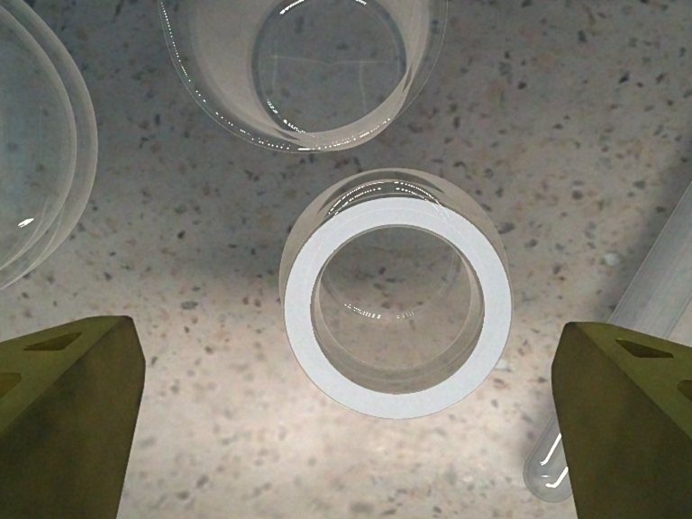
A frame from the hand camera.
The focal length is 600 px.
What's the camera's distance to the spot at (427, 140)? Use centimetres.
The spot at (427, 140) sits about 16cm away.
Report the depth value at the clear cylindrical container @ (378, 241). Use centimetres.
Roughly 16cm from the viewpoint.
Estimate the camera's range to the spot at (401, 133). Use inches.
Looks like 6in.
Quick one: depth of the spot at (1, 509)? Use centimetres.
I'd estimate 6cm.
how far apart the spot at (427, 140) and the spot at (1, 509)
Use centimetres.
I get 13cm.
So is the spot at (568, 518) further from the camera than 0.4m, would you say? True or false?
false
